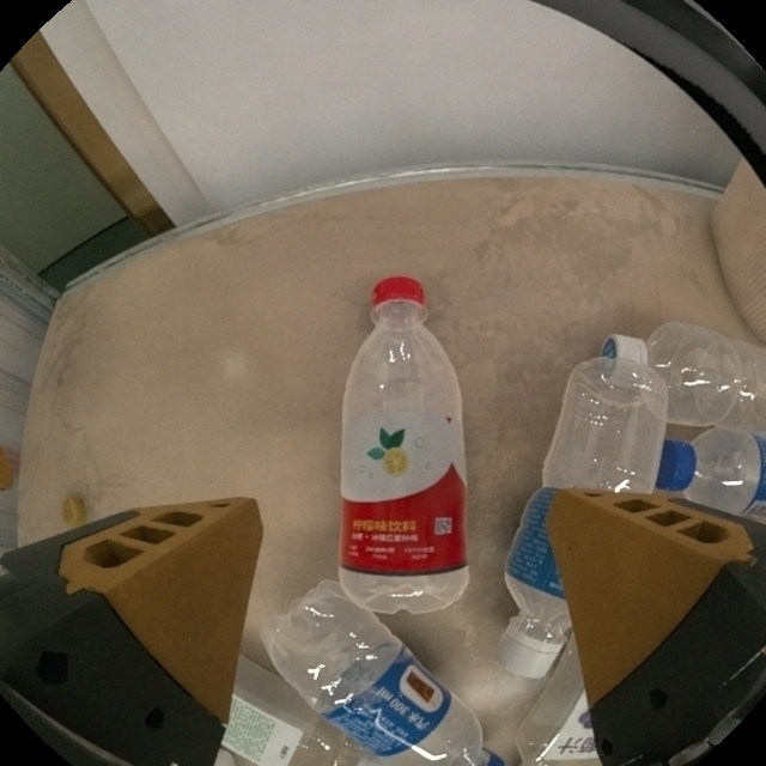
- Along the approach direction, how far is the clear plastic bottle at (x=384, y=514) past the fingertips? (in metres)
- About 0.030 metres.
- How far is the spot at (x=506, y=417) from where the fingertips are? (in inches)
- About 4.9 inches.
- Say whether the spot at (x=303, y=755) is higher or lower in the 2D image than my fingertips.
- Lower.
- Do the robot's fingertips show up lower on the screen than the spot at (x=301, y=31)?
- Yes.
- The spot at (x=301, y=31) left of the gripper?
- Yes.
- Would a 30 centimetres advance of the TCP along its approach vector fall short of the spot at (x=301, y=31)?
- No.
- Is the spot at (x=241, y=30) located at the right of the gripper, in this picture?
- No.
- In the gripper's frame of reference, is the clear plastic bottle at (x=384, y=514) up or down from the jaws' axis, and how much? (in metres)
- Down 0.025 metres.
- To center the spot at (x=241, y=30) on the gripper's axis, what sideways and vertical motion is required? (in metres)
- Left 0.137 metres, then up 0.317 metres.
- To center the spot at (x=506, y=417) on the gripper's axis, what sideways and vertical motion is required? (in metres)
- Right 0.068 metres, then down 0.017 metres.
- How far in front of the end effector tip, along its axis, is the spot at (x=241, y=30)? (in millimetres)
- About 187 millimetres.
